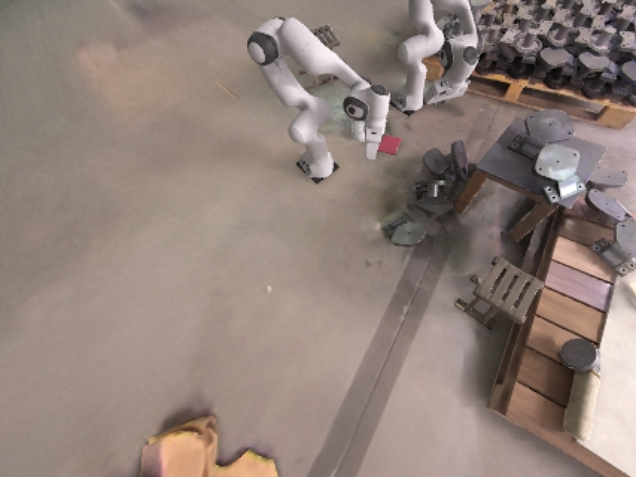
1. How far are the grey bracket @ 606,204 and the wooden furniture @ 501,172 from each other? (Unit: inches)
18.1 in
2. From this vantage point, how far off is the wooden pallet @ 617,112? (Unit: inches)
48.0 in
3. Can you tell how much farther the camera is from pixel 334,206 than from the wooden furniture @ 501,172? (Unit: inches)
17.6 in
